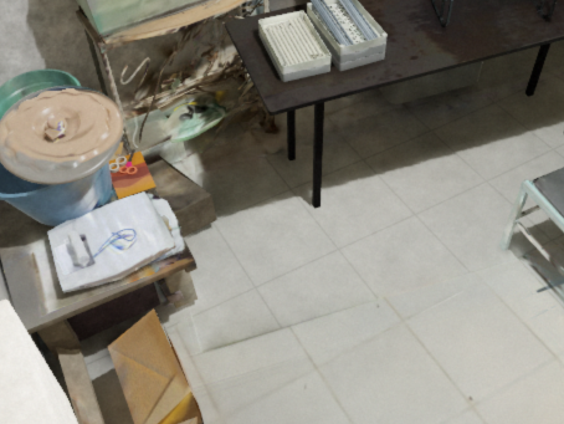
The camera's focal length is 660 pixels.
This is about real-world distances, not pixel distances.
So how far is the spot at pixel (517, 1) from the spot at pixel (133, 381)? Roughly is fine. 7 feet.
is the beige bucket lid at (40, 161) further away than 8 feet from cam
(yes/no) No.
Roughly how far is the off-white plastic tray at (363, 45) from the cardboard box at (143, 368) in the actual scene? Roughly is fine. 4 feet.
